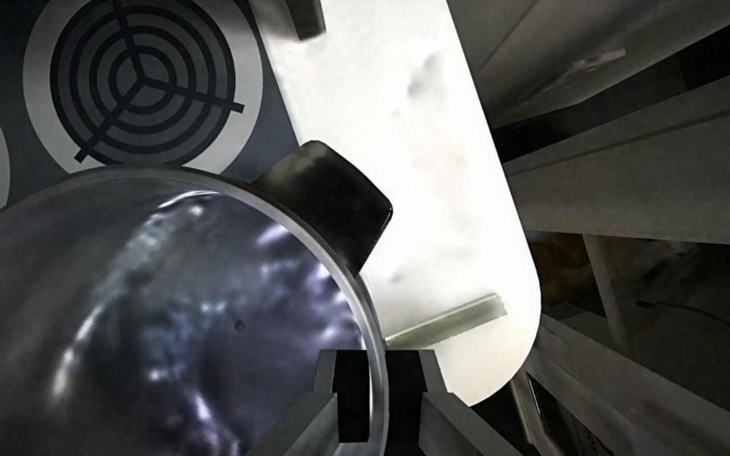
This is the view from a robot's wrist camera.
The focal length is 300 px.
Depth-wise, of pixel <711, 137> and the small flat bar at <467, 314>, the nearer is the small flat bar at <467, 314>.
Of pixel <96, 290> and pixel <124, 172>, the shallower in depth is pixel <124, 172>.
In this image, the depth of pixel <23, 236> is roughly 8.2 centimeters.
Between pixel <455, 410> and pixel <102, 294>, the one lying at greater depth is pixel <102, 294>.
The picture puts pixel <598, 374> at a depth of 53.1 centimeters.
